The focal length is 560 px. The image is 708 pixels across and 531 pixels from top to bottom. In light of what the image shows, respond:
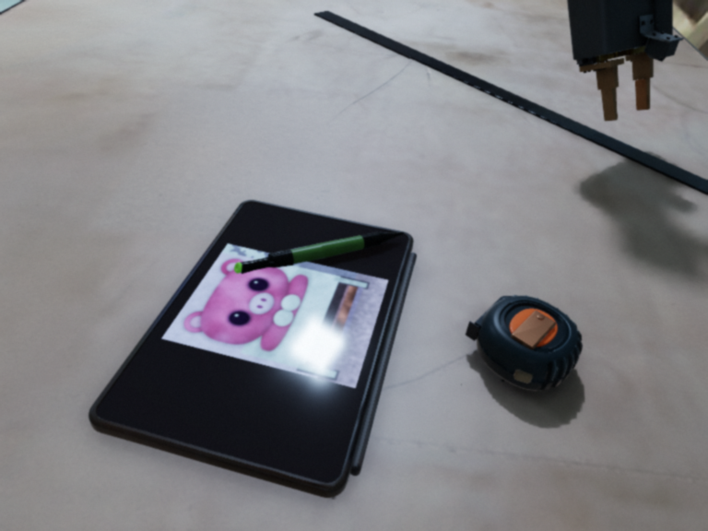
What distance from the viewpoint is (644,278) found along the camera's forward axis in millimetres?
514

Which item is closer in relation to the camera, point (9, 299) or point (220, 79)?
point (9, 299)

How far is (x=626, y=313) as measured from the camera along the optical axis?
1.563 ft

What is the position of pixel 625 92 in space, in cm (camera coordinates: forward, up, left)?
(84.4, 26.1, -41.1)

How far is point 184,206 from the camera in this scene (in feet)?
1.78

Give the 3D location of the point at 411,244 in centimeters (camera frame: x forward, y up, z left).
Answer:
(49.7, 1.8, -5.1)

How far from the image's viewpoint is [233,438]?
341mm

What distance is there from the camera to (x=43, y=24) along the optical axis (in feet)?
2.86

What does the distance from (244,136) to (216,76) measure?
0.572 feet

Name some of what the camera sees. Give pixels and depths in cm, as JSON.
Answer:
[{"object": "long black ruler", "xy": [357, 29], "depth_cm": 95.2}, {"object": "black tablet", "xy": [212, 371], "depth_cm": 37.8}]

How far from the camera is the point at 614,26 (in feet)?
1.90

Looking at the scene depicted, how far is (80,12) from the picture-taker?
0.92 meters

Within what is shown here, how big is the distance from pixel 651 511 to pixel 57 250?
488 mm

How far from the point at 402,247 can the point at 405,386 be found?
5.46 inches

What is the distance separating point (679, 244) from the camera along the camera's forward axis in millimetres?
558

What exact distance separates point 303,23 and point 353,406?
794 mm

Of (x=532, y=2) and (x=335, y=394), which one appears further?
(x=532, y=2)

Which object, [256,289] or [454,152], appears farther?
[454,152]
